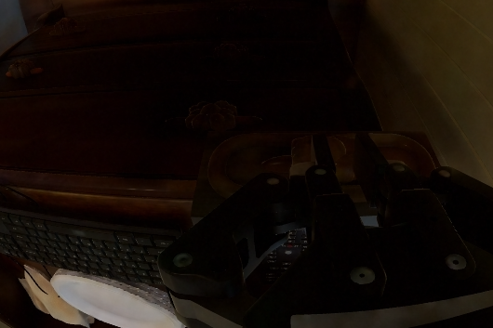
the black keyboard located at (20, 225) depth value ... 33.5 cm
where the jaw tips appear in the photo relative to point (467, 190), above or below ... above
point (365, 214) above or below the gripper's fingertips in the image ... below
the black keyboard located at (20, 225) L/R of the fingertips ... left
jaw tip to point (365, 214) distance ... 5.7 cm
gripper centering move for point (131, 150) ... left: 21.7 cm, down: 9.4 cm
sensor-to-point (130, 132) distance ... 41.1 cm
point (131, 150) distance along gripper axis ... 20.0 cm
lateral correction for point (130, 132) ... left
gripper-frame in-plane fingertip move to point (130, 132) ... left: 23.1 cm, down: 8.3 cm
